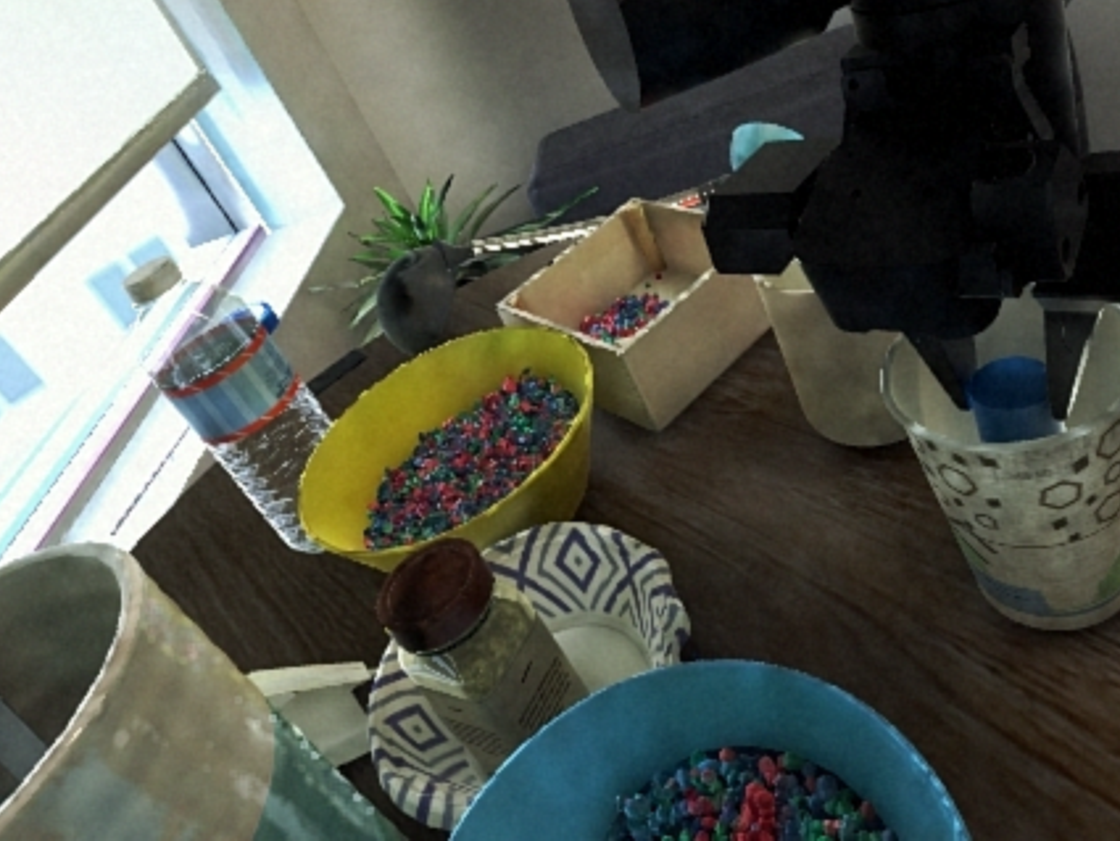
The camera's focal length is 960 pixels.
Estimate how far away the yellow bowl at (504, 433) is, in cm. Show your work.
True size ≈ 17.2 cm
Edge pixels: (298, 508), (592, 401)
Size in pixels = √((592 - 298)² + (508 - 401)²) = 313 px
Depth = focal length · true size / size in pixels = 960 · 17.2 / 313 = 52.8 cm
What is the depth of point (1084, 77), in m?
1.81
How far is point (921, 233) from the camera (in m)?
0.24
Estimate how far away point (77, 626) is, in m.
0.33
